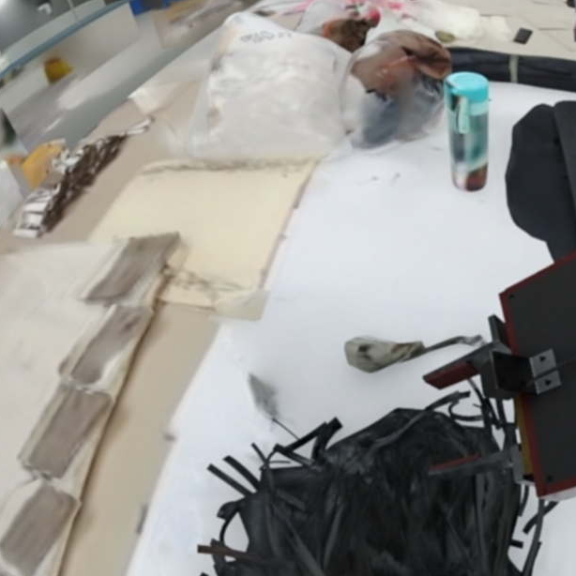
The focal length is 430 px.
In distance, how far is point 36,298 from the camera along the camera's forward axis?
0.840 metres

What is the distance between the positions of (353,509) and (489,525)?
0.141 m

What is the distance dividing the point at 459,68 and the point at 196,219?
0.784m

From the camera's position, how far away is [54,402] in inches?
25.42

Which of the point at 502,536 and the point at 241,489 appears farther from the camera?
the point at 241,489

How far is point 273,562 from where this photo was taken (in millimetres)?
375

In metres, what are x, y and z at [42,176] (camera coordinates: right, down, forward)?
(-0.805, -0.342, 1.222)

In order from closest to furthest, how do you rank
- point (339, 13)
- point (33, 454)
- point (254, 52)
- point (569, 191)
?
point (33, 454) < point (569, 191) < point (254, 52) < point (339, 13)

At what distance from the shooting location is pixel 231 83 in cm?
89.4

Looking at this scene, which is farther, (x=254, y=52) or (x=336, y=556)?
(x=254, y=52)

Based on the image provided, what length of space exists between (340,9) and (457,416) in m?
1.316

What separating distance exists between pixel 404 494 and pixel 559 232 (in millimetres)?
497

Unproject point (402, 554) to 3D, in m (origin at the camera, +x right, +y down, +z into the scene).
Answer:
(0.102, 0.262, 0.356)

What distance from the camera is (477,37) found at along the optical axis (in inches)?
47.80

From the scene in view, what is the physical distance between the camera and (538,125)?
0.729m

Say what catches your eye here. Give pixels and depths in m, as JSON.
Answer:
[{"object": "beige sheet", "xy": [249, 229], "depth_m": 0.797}, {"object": "plastic bag", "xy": [377, 100], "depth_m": 0.785}]

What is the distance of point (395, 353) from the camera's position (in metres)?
0.516

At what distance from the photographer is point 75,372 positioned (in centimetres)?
65.2
